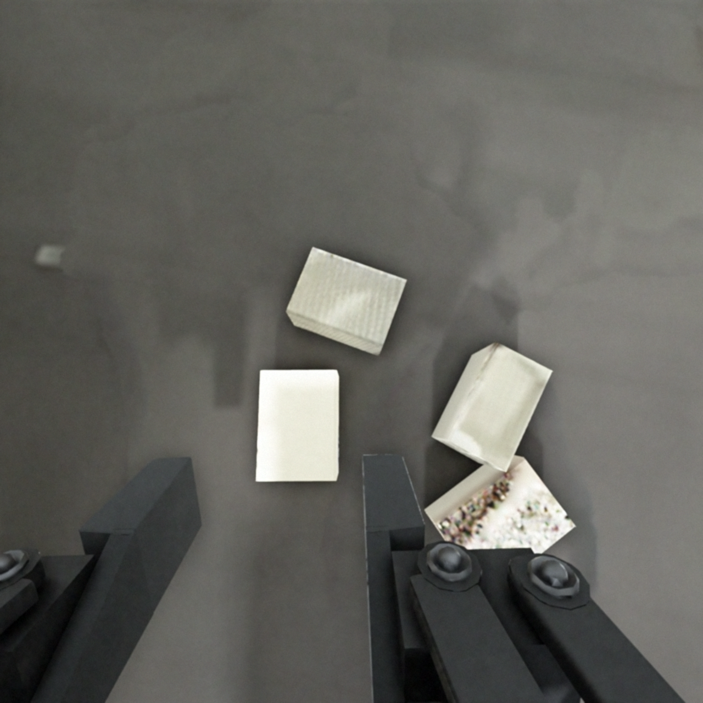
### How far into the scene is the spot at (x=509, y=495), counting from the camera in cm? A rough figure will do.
8 centimeters

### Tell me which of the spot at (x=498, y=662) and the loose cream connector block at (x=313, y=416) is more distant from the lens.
the loose cream connector block at (x=313, y=416)

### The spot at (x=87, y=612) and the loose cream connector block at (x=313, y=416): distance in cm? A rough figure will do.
5 centimeters

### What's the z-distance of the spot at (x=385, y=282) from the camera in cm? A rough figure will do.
9 centimeters

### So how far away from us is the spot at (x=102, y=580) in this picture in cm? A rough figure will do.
5 centimeters

